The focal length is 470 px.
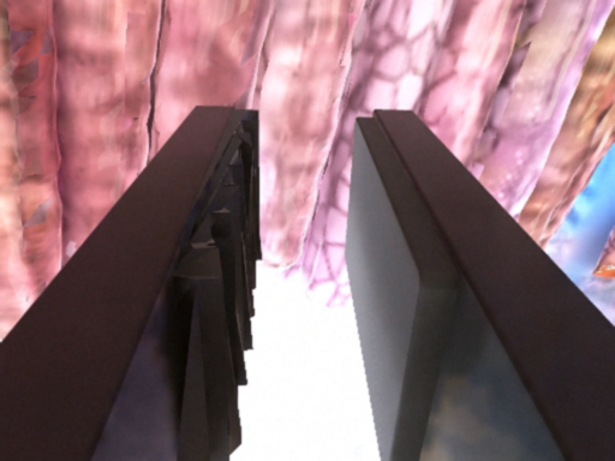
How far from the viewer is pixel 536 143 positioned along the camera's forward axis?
117mm

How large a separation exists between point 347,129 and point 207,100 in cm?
4.0

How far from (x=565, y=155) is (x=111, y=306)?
126 mm

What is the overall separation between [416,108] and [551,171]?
0.138 ft

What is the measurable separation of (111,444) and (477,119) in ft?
0.367

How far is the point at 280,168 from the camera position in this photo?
10.8cm

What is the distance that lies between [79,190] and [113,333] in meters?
0.086

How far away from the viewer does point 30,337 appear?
2.8 centimetres

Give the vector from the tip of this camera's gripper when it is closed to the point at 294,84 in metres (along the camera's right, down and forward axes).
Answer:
(-0.002, -0.024, 0.017)

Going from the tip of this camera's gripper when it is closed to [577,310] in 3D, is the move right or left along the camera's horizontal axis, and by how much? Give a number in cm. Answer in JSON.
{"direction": "right", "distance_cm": 1.9}

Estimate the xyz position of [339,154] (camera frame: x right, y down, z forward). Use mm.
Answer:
(8, -20, 125)

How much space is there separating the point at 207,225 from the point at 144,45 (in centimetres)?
7.0

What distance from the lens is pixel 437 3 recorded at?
0.102 m

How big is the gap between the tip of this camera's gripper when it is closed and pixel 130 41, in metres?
0.047

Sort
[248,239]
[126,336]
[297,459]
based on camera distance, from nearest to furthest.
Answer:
[126,336], [248,239], [297,459]

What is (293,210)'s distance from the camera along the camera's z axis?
11.5cm

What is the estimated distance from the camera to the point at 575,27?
104mm

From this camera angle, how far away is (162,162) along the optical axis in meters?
0.053

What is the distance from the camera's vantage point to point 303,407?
11.39 inches

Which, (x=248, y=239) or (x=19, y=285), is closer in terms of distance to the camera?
(x=248, y=239)

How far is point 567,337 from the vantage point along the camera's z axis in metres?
0.029

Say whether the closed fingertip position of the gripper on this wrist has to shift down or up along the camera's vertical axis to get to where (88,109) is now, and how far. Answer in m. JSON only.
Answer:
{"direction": "up", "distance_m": 0.017}

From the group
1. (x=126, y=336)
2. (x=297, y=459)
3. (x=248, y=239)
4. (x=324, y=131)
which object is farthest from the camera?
(x=297, y=459)

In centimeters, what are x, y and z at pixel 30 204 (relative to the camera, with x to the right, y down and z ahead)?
(-5.5, -0.5, 9.4)

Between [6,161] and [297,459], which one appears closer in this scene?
[6,161]

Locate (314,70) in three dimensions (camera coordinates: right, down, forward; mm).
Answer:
(1, -34, 98)

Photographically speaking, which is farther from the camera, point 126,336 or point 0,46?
point 0,46
